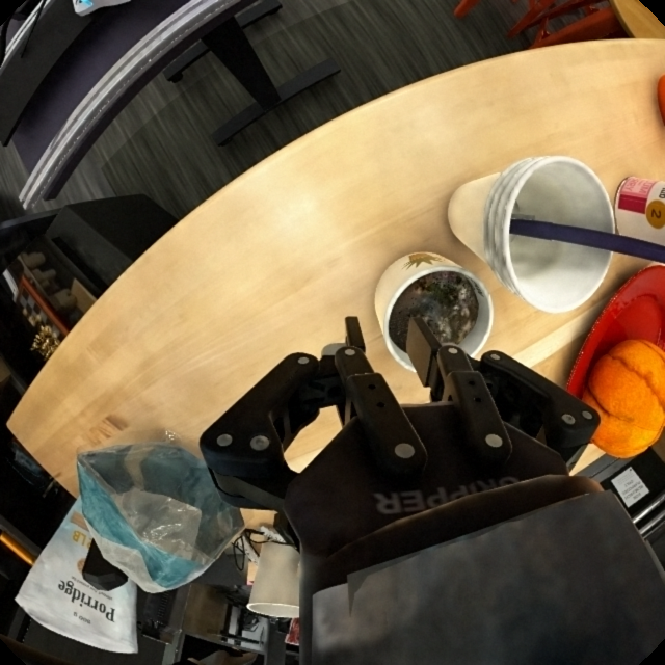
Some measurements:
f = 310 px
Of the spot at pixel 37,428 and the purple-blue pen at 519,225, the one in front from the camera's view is the purple-blue pen at 519,225.
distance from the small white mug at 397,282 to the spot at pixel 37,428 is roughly 22.9 inches
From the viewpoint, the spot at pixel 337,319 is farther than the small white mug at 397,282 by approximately 2.3 inches.
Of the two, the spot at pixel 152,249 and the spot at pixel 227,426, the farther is the spot at pixel 152,249.
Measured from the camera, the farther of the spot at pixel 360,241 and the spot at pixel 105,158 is the spot at pixel 105,158.
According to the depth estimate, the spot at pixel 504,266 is 5.2 inches from the camera.
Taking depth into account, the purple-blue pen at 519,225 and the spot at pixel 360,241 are 4.6 inches apart.
